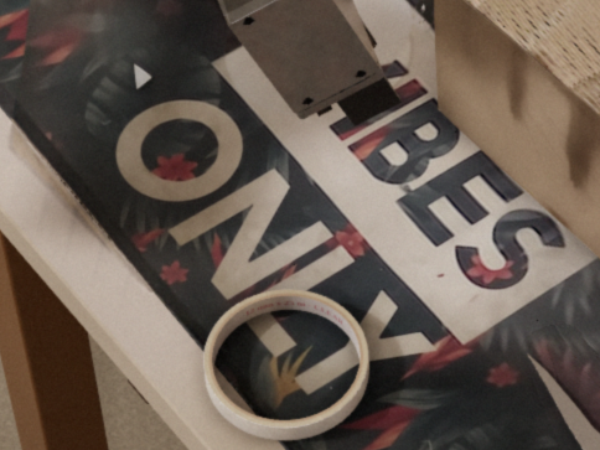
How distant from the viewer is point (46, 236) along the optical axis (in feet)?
4.496

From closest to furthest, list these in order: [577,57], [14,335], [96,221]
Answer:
[577,57], [96,221], [14,335]

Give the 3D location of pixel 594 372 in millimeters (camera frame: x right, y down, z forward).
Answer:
(150, 75, 1305)

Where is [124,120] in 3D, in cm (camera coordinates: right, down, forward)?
(-9.7, -5.7, 141.3)

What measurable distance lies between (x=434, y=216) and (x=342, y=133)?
75mm

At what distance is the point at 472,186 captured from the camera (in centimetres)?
137.8

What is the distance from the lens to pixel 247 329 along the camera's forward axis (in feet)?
4.358

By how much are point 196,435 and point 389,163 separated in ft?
0.645

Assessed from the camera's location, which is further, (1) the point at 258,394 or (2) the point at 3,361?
(2) the point at 3,361

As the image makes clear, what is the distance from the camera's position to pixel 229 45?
4.732ft

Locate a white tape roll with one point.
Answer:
(242, 313)

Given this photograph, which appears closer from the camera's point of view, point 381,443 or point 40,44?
point 381,443

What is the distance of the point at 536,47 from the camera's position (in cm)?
128.0

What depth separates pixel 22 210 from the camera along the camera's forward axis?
4.531 ft

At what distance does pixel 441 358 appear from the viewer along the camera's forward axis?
1.313 metres

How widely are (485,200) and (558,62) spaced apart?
4.86 inches

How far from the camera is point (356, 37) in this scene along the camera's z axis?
112.0cm

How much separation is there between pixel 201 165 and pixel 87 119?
0.236ft
